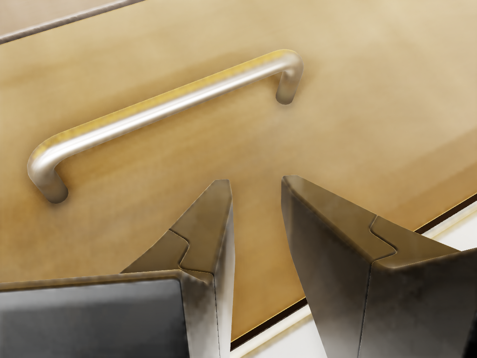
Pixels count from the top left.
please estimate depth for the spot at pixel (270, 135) 17.4 cm
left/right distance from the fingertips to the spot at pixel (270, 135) 1.4 cm to the right
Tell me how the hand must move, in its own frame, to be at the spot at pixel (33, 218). 7.6 cm to the left / 2.4 cm down / 3.3 cm forward
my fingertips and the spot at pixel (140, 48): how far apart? 10.9 cm
